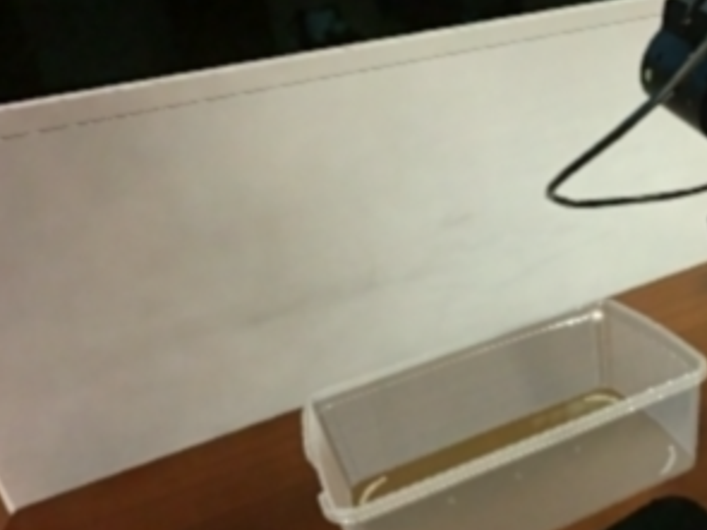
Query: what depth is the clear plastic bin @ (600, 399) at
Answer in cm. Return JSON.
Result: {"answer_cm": 63.2}
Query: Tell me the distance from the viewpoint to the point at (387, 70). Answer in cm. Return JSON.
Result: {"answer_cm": 72.6}
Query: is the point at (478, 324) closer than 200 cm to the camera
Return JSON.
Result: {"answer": true}
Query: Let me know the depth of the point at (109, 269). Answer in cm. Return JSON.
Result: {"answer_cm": 73.7}
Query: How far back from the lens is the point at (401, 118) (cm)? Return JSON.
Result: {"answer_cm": 74.3}
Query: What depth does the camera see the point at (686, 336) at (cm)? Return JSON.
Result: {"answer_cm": 69.9}
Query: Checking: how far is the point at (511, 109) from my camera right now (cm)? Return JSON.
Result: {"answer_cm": 76.1}
